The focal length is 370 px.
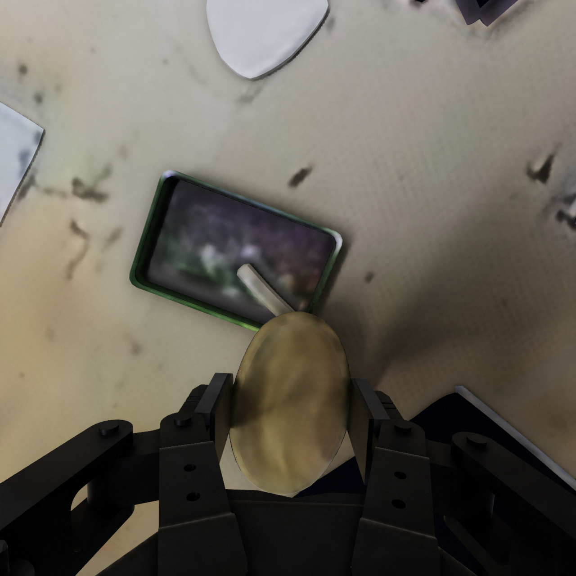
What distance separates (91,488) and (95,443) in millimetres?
14

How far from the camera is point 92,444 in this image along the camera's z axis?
0.09m

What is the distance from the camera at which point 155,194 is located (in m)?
0.16

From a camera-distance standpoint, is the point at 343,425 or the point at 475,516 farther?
the point at 343,425

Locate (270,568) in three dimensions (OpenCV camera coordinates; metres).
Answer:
(-0.003, 0.046, 0.061)

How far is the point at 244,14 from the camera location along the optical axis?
0.17 m

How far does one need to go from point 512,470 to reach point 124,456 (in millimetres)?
96

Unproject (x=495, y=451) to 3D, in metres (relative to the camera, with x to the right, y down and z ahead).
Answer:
(0.054, 0.042, 0.097)

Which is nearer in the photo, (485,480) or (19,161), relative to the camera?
(485,480)

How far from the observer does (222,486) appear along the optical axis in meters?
0.07

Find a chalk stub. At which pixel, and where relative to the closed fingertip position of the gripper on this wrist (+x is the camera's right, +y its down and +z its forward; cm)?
(243, 273), offset (-2.1, -5.2, 2.3)

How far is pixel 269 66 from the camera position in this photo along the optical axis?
6.68 inches

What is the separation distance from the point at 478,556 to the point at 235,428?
0.09 metres

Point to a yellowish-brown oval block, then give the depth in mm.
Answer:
(281,383), 145 mm

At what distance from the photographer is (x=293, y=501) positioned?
79mm

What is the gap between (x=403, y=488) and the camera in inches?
2.89

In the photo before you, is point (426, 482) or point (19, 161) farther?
point (19, 161)

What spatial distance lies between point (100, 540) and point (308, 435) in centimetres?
7.8

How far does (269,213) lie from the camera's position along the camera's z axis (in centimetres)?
17.4
